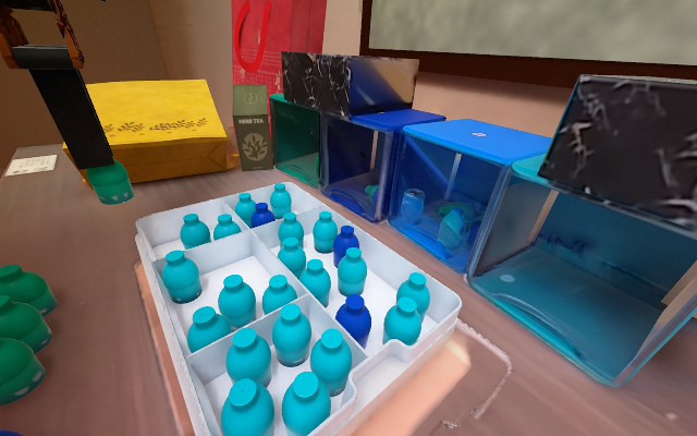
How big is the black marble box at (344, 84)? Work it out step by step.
Actual size ~ 17.9 cm
Opposite edges: (283, 81), (414, 89)
Apparent size = sqrt((414 - 283)**2 + (89 - 81)**2) = 131 px
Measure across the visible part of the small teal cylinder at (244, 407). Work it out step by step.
Actual size ~ 2.5 cm
Opposite edges: (222, 407), (274, 407)
Apparent size = 274 - 222 = 52 px
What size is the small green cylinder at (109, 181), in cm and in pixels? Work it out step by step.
Actual size ~ 3.1 cm
Opposite edges: (104, 166), (117, 203)
Apparent size = sqrt((117 - 104)**2 + (203 - 166)**2) = 39 px
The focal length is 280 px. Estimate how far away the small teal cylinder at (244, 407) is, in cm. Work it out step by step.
Depth = focal length * actual size / apparent size = 280 * 2.5 / 52 = 13.5 cm
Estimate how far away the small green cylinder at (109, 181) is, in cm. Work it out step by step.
Depth = focal length * actual size / apparent size = 280 * 3.1 / 39 = 22.3 cm
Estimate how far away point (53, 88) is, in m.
0.179
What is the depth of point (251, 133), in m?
0.445
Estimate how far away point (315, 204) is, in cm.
32.5
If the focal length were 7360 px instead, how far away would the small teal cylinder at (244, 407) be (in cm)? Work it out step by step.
Depth = focal length * actual size / apparent size = 7360 * 2.5 / 52 = 353.8 cm
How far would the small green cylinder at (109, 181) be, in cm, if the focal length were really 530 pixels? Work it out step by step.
Depth = focal length * actual size / apparent size = 530 * 3.1 / 39 = 42.1 cm
